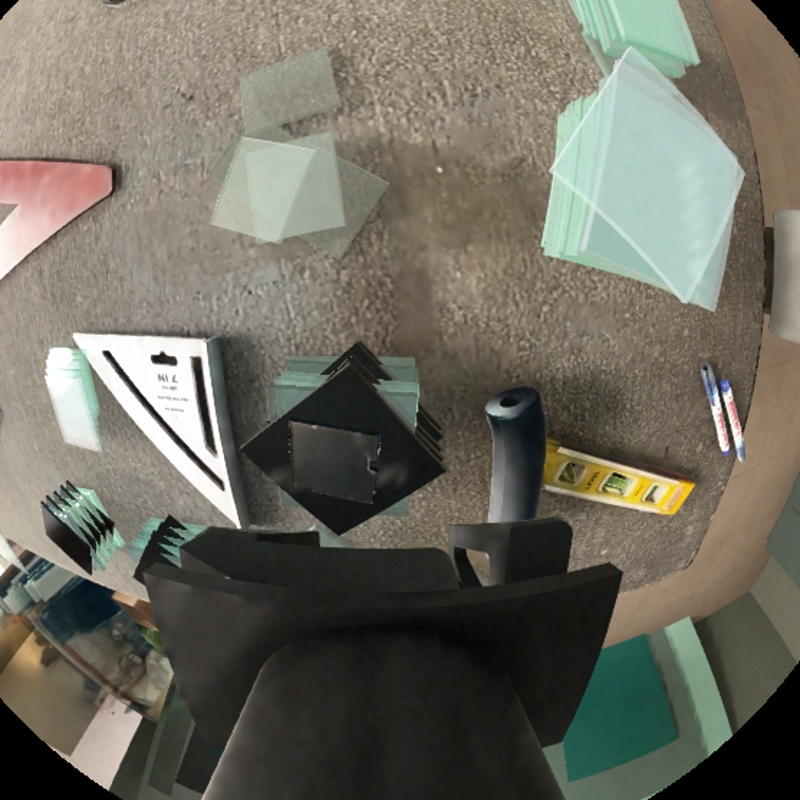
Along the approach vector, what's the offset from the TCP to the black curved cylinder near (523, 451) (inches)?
2.2 in

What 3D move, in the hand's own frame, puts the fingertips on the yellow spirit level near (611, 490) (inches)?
right: 8.2 in, down: 0.9 in, forward: 4.5 in

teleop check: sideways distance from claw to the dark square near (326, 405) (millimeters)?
left: 33 mm

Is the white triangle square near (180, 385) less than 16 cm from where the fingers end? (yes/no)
no

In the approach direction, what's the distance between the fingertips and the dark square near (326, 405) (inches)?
1.7 in

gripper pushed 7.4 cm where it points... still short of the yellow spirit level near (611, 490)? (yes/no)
yes

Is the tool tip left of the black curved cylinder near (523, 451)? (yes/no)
yes

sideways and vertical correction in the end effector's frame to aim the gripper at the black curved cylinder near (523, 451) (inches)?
right: 3.5 in, up: 1.3 in

